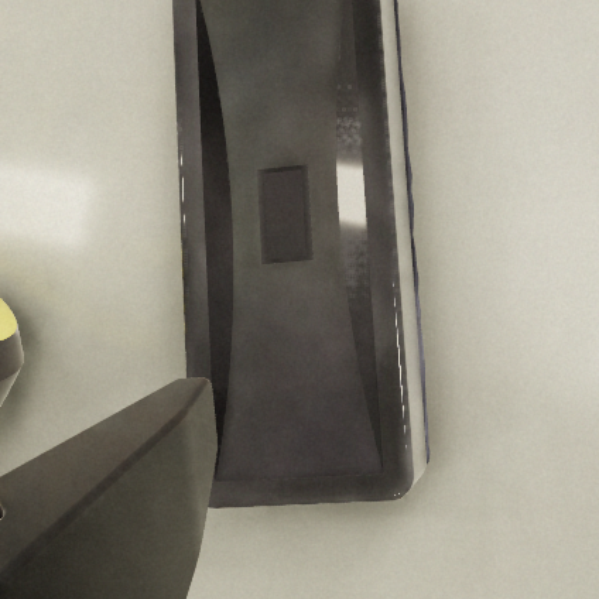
Measured left/right from the fingertips, point x=280, y=254 sits 3.0 cm left.
Measured left/right from the fingertips, the black duster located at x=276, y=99 sits 3.2 cm left.
Measured left/right from the fingertips, point x=201, y=21 sits 4.9 cm left.
Measured left/right from the fingertips, point x=315, y=469 sits 2.2 cm left.
Projected onto the approach axis, the distance from the fingertips to point x=201, y=21 comes to 10.3 cm.
To be level with the black duster, the gripper must still advance 9.3 cm.
